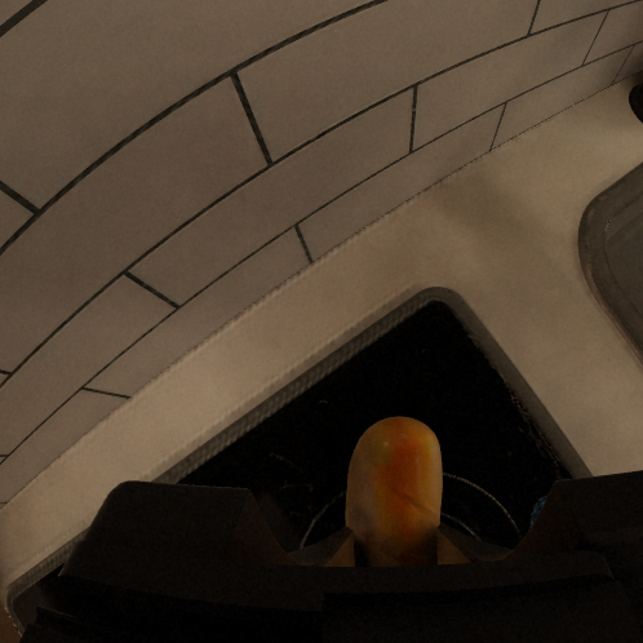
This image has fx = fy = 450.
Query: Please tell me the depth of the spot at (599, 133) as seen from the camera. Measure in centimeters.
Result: Roughly 19 centimetres.
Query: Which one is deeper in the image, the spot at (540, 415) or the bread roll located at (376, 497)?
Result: The spot at (540, 415) is further.
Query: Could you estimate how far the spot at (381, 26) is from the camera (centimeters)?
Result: The depth is 9 centimetres.
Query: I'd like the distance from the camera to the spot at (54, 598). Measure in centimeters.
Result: Depth: 16 centimetres.
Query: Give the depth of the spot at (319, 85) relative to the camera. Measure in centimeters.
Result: Around 10 centimetres.
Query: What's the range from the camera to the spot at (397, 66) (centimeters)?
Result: About 11 centimetres.
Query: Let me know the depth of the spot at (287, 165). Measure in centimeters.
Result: About 12 centimetres.
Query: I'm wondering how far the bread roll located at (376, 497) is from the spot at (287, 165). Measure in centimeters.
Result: I'd say 10 centimetres.
